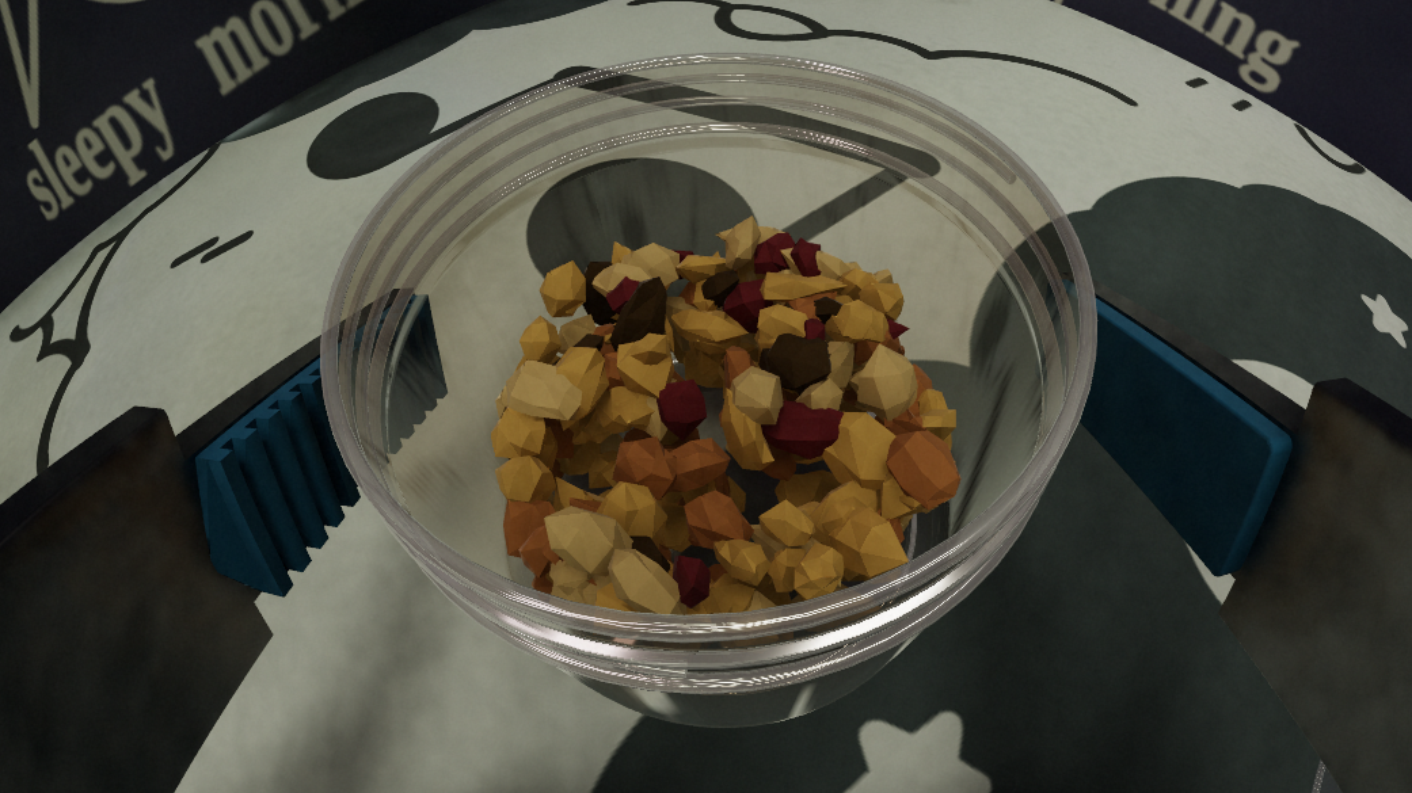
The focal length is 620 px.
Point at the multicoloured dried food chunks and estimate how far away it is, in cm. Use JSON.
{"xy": [784, 424], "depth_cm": 7.8}
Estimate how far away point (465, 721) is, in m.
0.079
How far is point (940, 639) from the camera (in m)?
0.090
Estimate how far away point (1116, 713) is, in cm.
7.7
